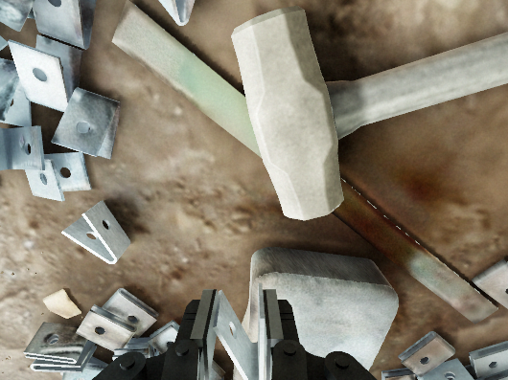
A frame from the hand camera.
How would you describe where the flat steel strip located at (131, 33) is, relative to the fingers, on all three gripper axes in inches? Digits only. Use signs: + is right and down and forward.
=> (-2.8, -5.5, +3.8)
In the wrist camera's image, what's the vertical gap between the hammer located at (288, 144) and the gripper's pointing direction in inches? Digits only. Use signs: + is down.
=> -3.0
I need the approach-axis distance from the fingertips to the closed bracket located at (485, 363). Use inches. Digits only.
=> 3.8
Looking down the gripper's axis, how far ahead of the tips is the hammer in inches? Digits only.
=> 2.0
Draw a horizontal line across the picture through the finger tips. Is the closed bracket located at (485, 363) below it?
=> yes
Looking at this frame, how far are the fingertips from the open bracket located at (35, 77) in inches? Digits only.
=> 7.5
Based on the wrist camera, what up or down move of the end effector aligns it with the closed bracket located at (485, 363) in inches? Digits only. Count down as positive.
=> +5.2
